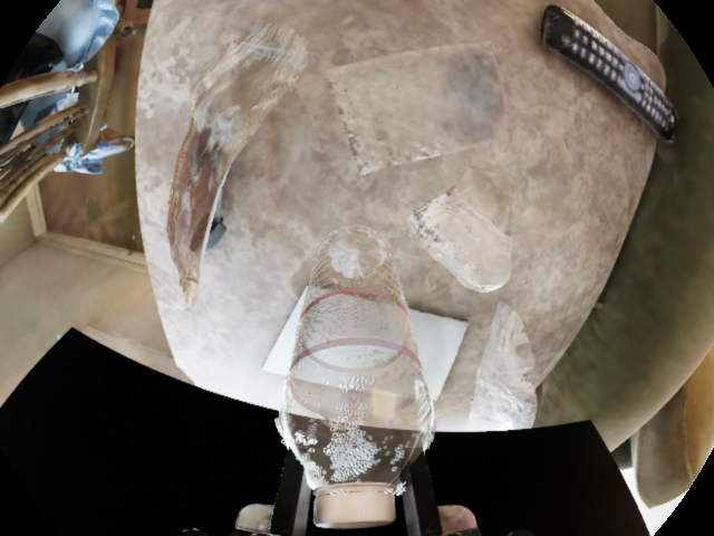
Of the crumpled translucent plastic sheet near (508, 384) and the flat clear packet, the one with less distance to the fingertips is the flat clear packet.
For the jaws to reach the black remote control, they need to travel 16.2 cm to the right, 23.7 cm up and 10.1 cm forward.
Seen from the wrist camera, the clear plastic packaging near (481, 208) is offset from the fingertips by 9.3 cm to the right.
The left-right offset of the crumpled transparent plastic bag near (208, 143) with respect to the end effector is 9.9 cm to the left.
In this camera frame, the fingers aim at the crumpled transparent plastic bag near (208, 143) once they move up.
